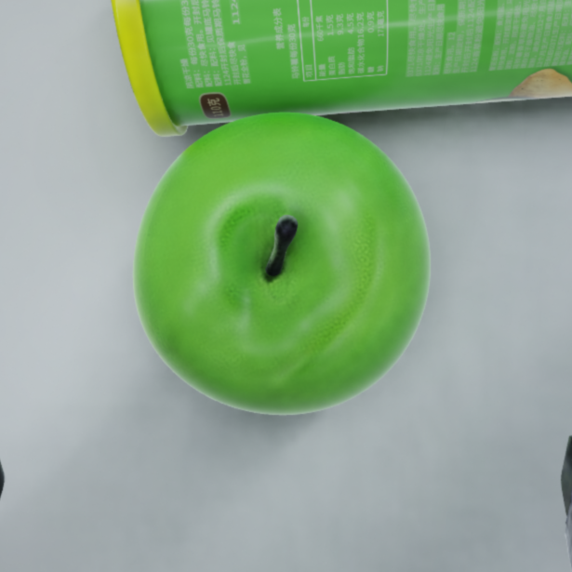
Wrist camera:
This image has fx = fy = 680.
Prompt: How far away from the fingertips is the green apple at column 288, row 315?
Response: around 52 millimeters

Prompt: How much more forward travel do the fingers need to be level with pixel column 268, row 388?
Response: around 48 millimeters

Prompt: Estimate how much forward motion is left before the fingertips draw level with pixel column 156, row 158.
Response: around 139 millimeters

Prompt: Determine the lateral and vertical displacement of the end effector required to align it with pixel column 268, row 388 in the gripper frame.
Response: left: 7 millimeters, down: 25 millimeters

